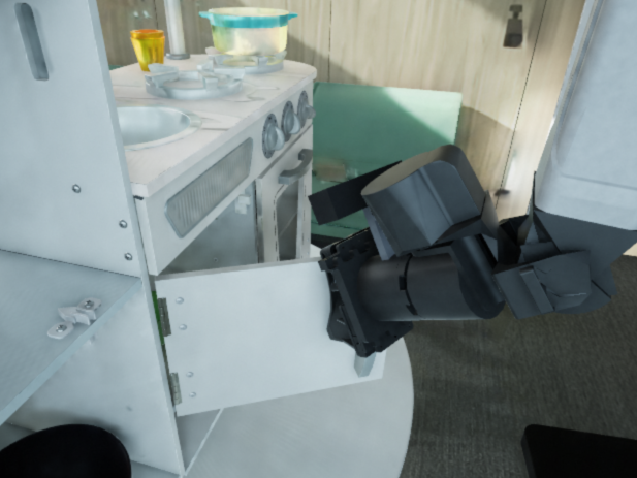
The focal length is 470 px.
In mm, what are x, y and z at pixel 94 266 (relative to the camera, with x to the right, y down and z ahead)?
(-199, 25, 410)

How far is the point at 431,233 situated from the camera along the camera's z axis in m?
0.30

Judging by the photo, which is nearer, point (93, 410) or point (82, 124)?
point (82, 124)

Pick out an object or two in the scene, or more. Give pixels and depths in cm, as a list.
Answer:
- yellow pot (230, 24): 69.9 cm
- sink basin (137, 119): 55.5 cm
- small orange-yellow cup (147, 50): 70.9 cm

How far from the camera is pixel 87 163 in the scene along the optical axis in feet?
1.17

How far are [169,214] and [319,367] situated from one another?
240mm

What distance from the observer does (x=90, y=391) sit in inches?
20.06

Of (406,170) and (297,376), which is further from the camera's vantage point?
(297,376)

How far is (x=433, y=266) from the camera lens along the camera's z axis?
12.91 inches

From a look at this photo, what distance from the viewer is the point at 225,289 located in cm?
43.5

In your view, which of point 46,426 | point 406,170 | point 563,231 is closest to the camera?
point 563,231

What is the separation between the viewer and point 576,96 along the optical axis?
24.3 cm

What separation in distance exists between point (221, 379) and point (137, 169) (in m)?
0.24

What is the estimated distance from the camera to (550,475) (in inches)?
23.70

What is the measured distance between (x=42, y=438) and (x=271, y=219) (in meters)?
0.38

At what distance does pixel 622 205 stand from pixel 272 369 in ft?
1.21

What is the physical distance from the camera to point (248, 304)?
0.45 metres

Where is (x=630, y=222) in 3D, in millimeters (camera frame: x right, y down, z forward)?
(166, -9, 250)
